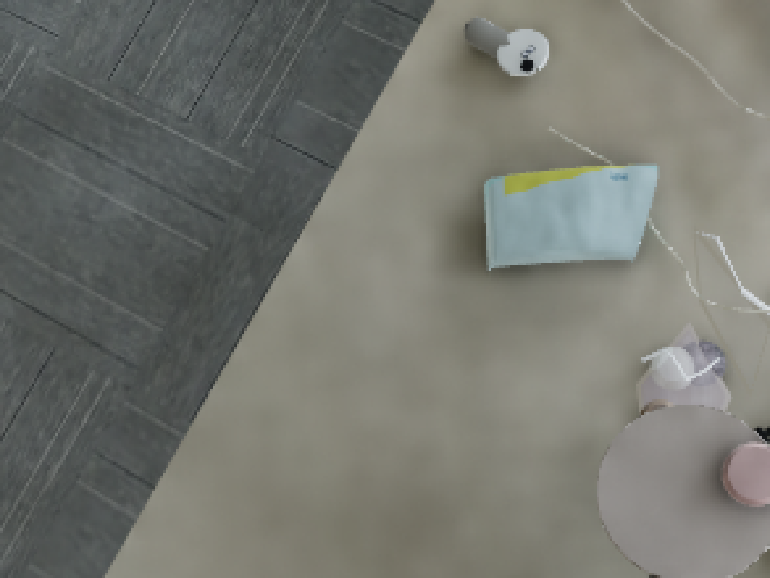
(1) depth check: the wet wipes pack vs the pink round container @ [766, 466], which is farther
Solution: wet wipes pack
